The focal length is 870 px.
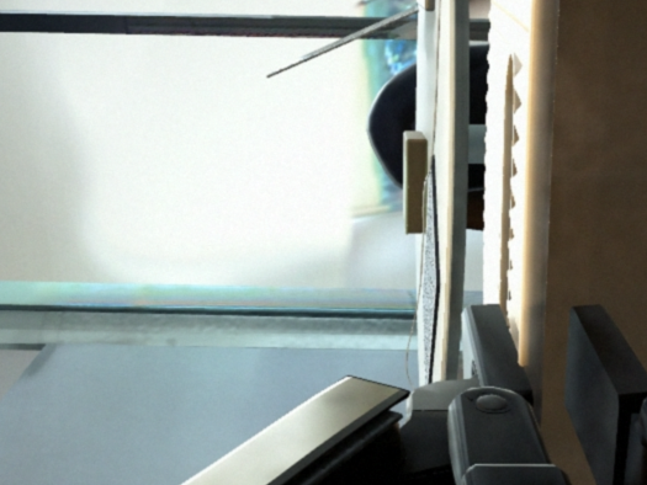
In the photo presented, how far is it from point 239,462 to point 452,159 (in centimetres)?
76.3

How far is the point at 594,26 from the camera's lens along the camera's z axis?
270 millimetres

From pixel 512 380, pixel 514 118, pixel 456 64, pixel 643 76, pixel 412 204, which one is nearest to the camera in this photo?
pixel 512 380

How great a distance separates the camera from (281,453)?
0.105 metres

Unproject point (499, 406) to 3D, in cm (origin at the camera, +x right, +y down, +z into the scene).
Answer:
(2.5, 2.3, 12.1)

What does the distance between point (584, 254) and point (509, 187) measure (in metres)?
0.111

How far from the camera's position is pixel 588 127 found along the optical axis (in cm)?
28.0

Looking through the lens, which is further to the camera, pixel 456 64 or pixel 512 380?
pixel 456 64

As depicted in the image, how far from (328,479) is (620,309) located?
0.710ft

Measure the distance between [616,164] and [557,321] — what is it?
0.058 meters

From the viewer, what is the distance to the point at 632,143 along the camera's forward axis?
0.920 ft

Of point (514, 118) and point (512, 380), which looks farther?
point (514, 118)

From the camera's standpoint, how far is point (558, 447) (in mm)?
316

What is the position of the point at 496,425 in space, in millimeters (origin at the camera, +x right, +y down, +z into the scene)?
(23, 25, 117)

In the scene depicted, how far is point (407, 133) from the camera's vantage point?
1.409m

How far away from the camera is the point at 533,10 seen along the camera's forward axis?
0.121 metres

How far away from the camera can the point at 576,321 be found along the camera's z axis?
15.9 centimetres

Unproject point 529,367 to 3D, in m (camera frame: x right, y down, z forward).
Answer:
(0.033, 0.020, 0.138)

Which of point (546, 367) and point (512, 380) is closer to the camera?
point (512, 380)

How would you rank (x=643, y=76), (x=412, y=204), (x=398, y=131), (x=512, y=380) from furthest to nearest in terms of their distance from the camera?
(x=398, y=131) → (x=412, y=204) → (x=643, y=76) → (x=512, y=380)

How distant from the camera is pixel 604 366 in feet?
0.453

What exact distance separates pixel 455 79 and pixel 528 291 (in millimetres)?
731
